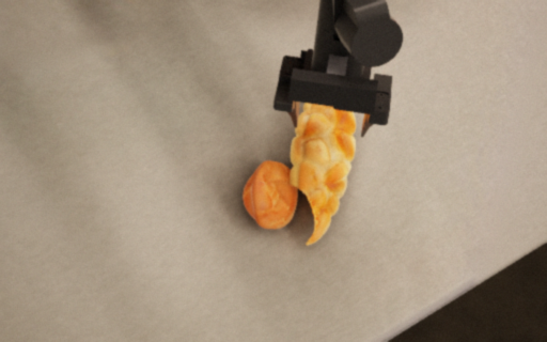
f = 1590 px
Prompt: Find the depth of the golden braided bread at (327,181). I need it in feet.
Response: 6.1

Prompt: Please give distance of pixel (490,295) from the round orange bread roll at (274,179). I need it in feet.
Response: 3.1

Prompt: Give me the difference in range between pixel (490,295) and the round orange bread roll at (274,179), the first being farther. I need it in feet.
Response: 2.8

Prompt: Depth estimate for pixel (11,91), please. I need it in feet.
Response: 6.2

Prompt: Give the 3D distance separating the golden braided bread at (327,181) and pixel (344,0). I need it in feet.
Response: 0.9

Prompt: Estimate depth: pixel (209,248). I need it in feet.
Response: 6.1

